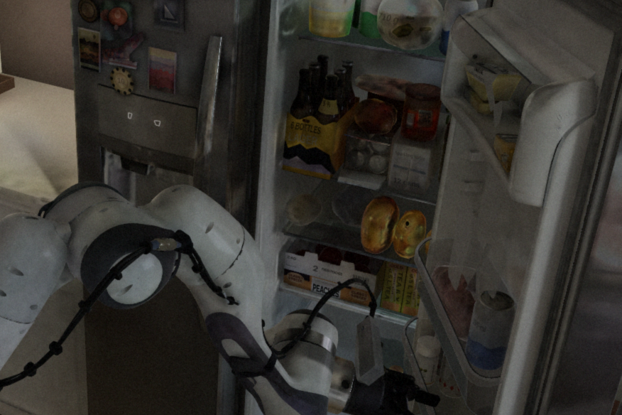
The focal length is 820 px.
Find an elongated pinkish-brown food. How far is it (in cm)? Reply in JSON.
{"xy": [385, 83], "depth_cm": 191.8}
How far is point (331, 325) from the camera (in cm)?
124.9
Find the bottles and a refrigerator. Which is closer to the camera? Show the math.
Bottles: pixel (312, 78), depth ~ 188.6 cm
Refrigerator: pixel (222, 96), depth ~ 165.0 cm
Compare the depths: 165.0 < 188.6
Closer: refrigerator
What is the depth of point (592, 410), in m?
1.193
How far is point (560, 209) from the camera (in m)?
1.082
